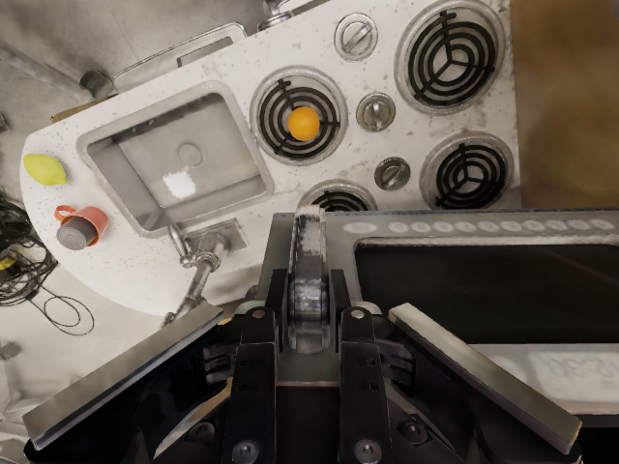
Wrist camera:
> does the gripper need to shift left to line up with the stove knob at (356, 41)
No
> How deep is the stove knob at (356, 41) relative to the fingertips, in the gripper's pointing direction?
31.1 cm
